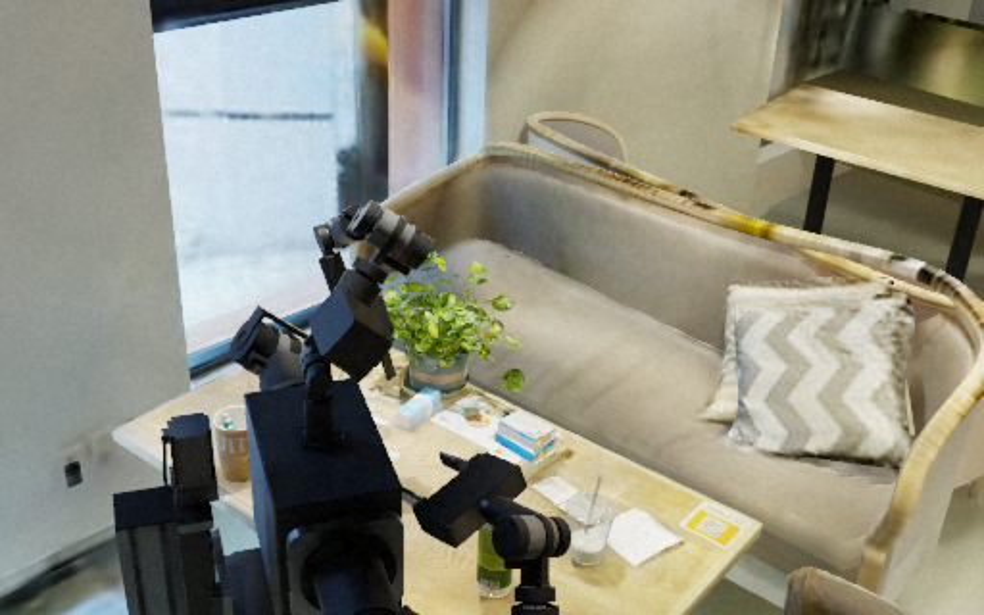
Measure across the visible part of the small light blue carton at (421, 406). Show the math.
Actual span ~ 12.4 cm
Endpoints: (396, 426), (440, 392)
Span in pixels = sqrt((440 - 396)**2 + (426 - 392)**2) = 56 px
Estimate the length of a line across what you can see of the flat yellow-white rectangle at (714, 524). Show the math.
Actual span ~ 10.1 cm
Endpoints: (692, 513), (739, 537)
Span in pixels = sqrt((739 - 692)**2 + (537 - 513)**2) = 53 px
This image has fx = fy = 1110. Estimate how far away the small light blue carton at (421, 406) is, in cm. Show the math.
Depth = focal length * actual span / span in pixels = 1110 * 12.4 / 56 = 245.8 cm
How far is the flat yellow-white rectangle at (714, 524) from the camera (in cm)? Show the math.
Depth = focal length * actual span / span in pixels = 1110 * 10.1 / 53 = 211.5 cm
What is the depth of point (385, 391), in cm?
244.7
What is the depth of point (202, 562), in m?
1.534
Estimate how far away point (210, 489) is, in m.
1.531
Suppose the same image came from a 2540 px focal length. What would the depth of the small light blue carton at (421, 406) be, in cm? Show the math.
Depth = focal length * actual span / span in pixels = 2540 * 12.4 / 56 = 562.4 cm
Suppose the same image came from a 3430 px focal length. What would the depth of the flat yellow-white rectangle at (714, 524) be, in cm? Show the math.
Depth = focal length * actual span / span in pixels = 3430 * 10.1 / 53 = 653.6 cm
